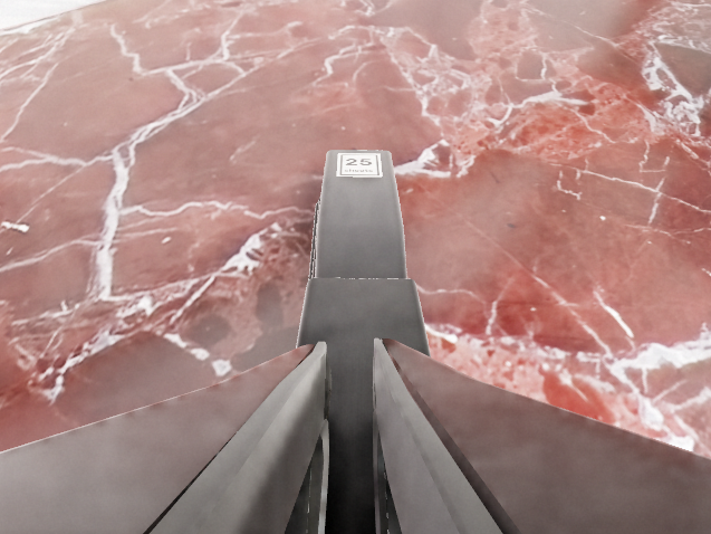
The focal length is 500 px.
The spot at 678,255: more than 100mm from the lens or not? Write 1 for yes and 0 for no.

1

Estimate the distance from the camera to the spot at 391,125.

240mm from the camera.

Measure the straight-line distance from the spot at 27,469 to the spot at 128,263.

~185mm

